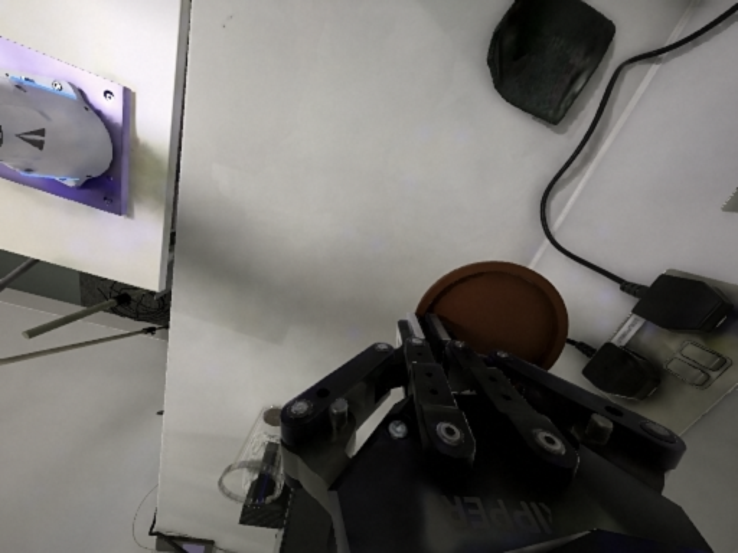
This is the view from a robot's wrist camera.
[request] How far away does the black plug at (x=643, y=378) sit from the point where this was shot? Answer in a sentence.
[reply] The camera is separated from the black plug at (x=643, y=378) by 22.0 cm.
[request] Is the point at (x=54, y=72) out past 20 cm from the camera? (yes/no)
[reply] yes
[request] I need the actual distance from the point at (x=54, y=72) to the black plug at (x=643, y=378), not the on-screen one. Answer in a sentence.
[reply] Measured in 3D, the distance from the point at (x=54, y=72) to the black plug at (x=643, y=378) is 96.9 cm.
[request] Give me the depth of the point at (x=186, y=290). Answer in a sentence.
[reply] The camera's distance to the point at (x=186, y=290) comes out to 39.8 cm.
